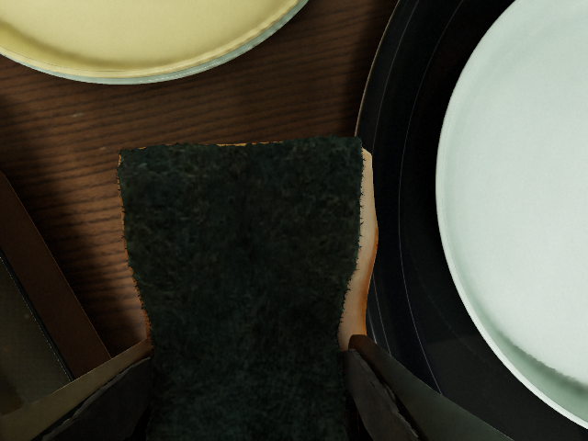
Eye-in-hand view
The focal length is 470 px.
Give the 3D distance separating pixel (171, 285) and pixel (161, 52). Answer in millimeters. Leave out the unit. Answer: 127
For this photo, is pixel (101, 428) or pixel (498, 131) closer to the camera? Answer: pixel (101, 428)
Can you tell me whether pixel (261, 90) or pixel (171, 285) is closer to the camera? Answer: pixel (171, 285)
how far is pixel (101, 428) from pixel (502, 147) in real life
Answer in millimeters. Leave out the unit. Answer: 171
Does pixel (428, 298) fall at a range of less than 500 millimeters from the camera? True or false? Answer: True.
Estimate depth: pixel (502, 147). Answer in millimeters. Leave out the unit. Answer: 185
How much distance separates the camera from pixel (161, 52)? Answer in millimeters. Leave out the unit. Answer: 183
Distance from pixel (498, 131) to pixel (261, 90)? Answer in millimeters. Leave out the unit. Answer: 96
